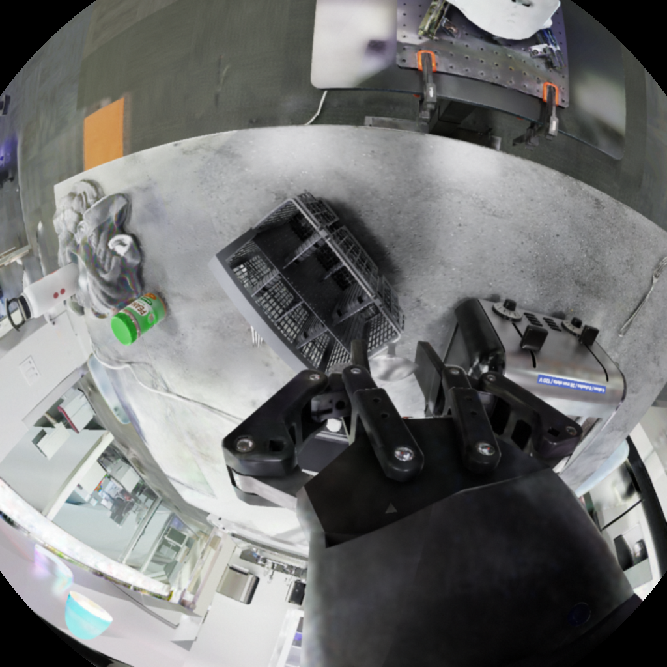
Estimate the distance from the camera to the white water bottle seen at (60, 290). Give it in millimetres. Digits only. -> 504
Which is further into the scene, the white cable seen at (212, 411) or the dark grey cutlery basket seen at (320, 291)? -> white cable
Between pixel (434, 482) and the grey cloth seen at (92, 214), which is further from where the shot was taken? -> grey cloth seen at (92, 214)
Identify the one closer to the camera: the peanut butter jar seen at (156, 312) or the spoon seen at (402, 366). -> spoon
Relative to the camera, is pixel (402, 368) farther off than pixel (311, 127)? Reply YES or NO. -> NO
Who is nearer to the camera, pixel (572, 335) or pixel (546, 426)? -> pixel (546, 426)
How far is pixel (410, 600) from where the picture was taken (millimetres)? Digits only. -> 26
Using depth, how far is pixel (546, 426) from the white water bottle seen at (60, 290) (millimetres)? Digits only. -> 939
